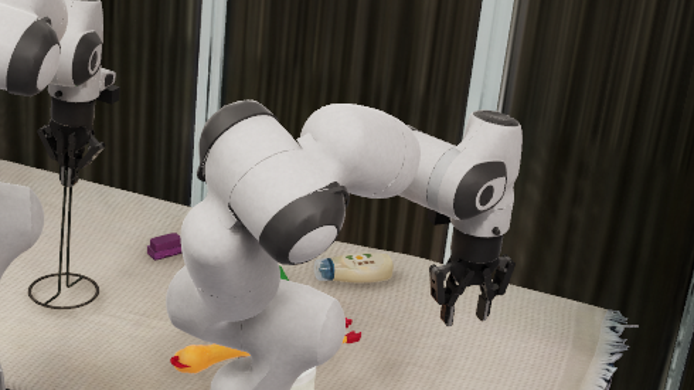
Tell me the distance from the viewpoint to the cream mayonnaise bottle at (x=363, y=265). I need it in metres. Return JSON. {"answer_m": 2.81}
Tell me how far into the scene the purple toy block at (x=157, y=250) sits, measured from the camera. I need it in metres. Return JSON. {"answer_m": 2.82}
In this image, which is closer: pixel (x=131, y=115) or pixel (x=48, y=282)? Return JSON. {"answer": "pixel (x=48, y=282)"}
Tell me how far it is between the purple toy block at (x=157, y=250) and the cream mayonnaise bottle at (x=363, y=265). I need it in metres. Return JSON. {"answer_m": 0.40}
